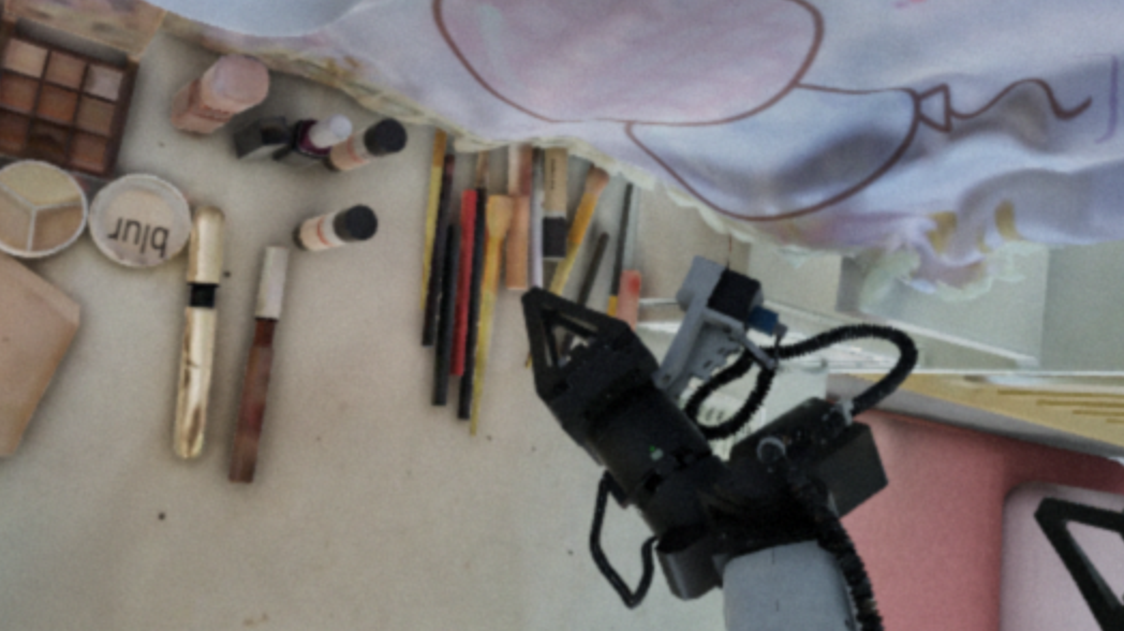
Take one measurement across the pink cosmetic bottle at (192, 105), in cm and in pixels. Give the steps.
Actual size: about 2.7 cm
Edges: (178, 90), (214, 129)
Size in the image = sqrt((214 - 178)^2 + (129 - 90)^2) = 53 px
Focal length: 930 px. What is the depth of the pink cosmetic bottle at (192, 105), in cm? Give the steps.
Depth = focal length * actual size / size in the image = 930 * 2.7 / 53 = 47.4 cm
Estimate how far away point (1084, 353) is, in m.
0.664
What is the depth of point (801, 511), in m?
0.433
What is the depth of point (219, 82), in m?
0.453
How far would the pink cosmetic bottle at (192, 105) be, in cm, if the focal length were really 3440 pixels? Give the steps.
Depth = focal length * actual size / size in the image = 3440 * 2.7 / 53 = 175.2 cm
